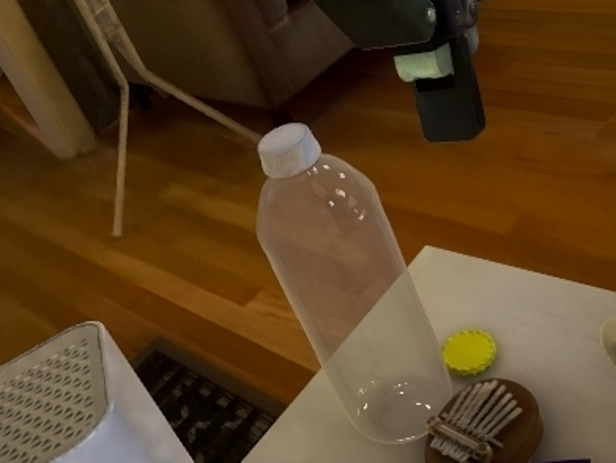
(1) Quick one: the clear bottle at [319, 251] or point [103, 235], which is farther out from the camera?
Solution: point [103, 235]
(2) camera to the yellow disc at [470, 347] distance pls
Solution: roughly 0.54m
(3) Could you estimate how much farther point [11, 309] is from the camera than point [249, 369]?
Solution: roughly 0.43m
(4) Please identify which of point [8, 265] and point [569, 440] is nearest the camera.
Solution: point [569, 440]
(5) Depth reading at point [500, 248]?
Solution: roughly 1.55m
(6) distance the clear bottle at [319, 251] and the yellow disc at [470, 347]
Solution: roughly 0.16m
(7) Give me the range from the camera to point [142, 263].
Solution: roughly 1.93m
